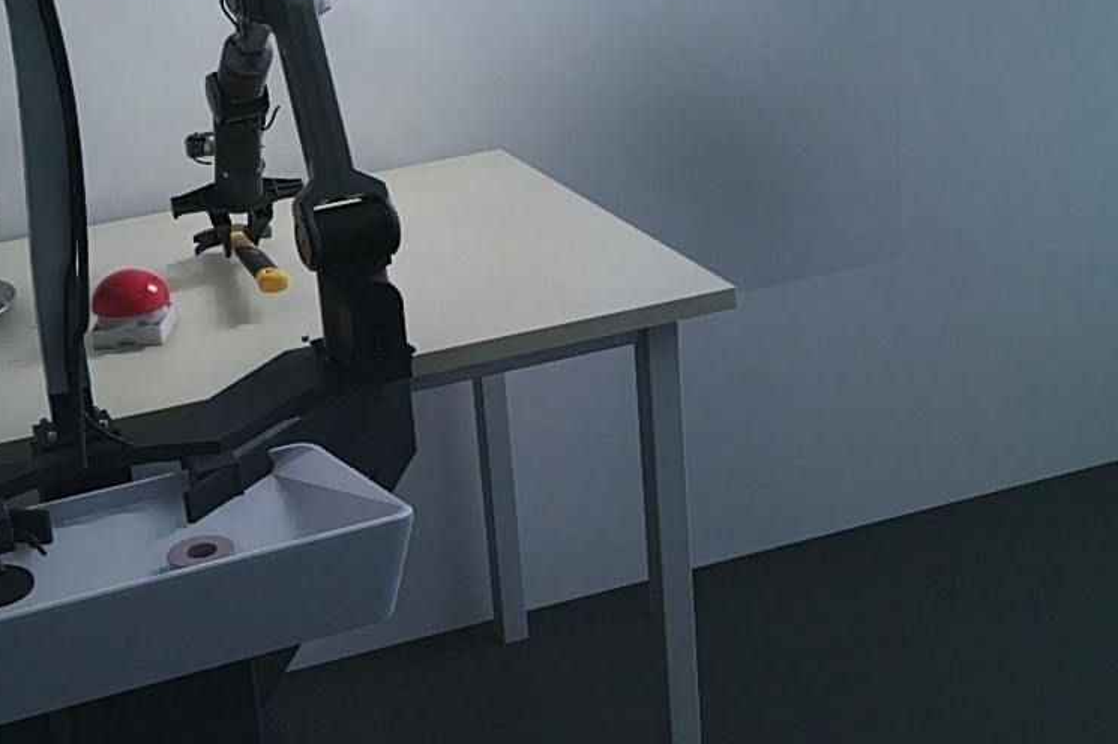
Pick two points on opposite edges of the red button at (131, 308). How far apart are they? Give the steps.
Real size ≈ 8.7 cm
Opposite edges: (128, 268), (134, 344)
Size in the image = sqrt((134 - 128)^2 + (344 - 268)^2) = 76 px
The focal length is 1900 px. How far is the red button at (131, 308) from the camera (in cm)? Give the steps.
Depth = focal length * real size / size in the image = 1900 * 8.7 / 76 = 217.5 cm
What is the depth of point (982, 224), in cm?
304.4
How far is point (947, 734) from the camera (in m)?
2.552
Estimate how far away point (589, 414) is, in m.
2.922
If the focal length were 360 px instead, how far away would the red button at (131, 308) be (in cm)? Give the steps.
Depth = focal length * real size / size in the image = 360 * 8.7 / 76 = 41.2 cm
